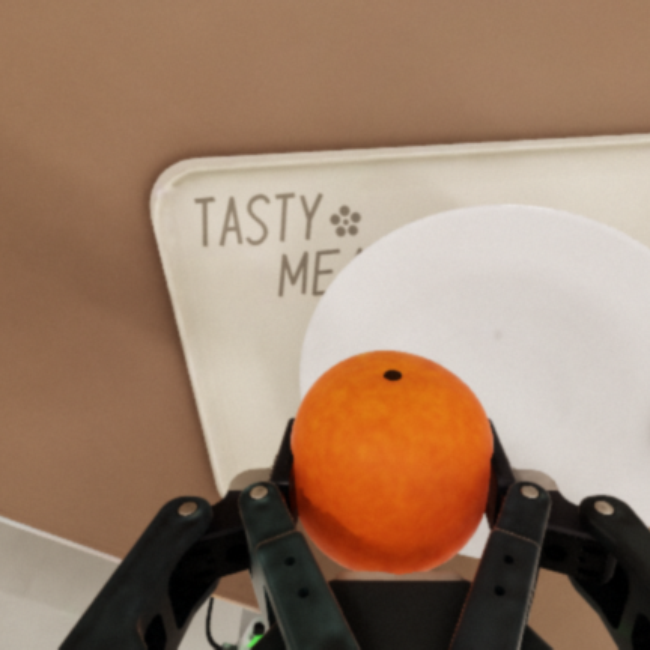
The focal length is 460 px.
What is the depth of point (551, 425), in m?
0.274
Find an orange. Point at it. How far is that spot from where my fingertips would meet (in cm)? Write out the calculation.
Where the fingertips would meet: pixel (389, 431), depth ≈ 18.3 cm
Orange: pixel (425, 459), depth ≈ 13.2 cm
Forward = object depth - fingertip depth = 13.2 - 18.3 = -5.1 cm
Right of the fingertips ≈ 0.9 cm
Down from the fingertips ≈ -0.3 cm
Straight-line distance = √(forward² + right² + down²) = √((-5.1)² + 0.9² + (-0.3)²) = 5.2 cm
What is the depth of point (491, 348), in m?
0.263
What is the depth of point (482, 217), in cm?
21.6
